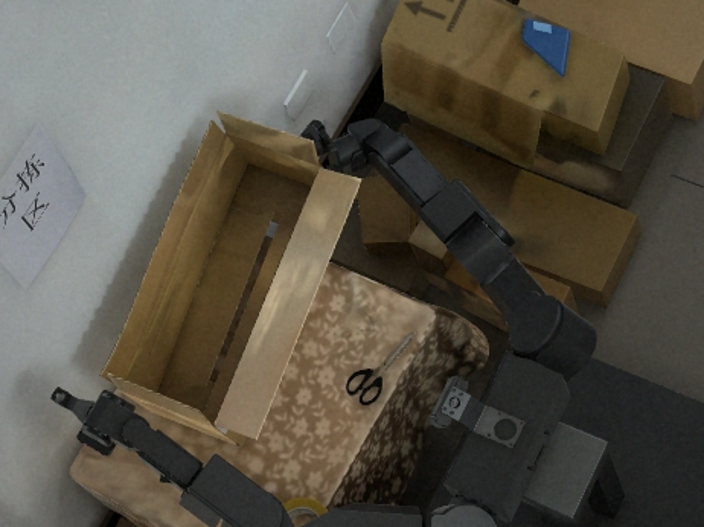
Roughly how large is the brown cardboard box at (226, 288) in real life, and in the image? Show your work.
Actual size ≈ 57.3 cm
Opposite edges: (173, 420), (290, 134)
Size in pixels = √((290 − 173)² + (420 − 134)²) = 309 px
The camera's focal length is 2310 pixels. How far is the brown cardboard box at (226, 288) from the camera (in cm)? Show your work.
Distance = focal length × actual size ÷ size in pixels = 2310 × 57.3 ÷ 309 = 428.4 cm
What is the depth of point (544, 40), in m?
4.67
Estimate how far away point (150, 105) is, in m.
4.16
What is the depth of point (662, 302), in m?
4.81
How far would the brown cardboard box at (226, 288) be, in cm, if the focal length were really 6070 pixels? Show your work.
Distance = focal length × actual size ÷ size in pixels = 6070 × 57.3 ÷ 309 = 1125.6 cm
